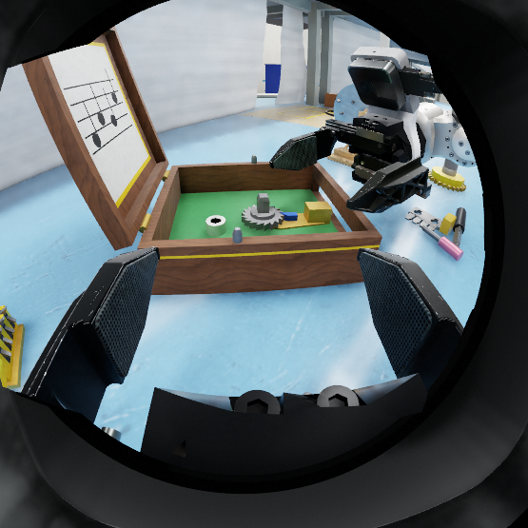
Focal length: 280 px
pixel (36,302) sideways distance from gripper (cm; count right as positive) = -17
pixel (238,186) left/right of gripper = left
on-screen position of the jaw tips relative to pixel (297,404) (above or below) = above
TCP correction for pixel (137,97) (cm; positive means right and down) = (-11, -6)
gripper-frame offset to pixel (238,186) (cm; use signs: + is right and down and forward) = (-1, 4, 20)
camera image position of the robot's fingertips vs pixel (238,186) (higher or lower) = lower
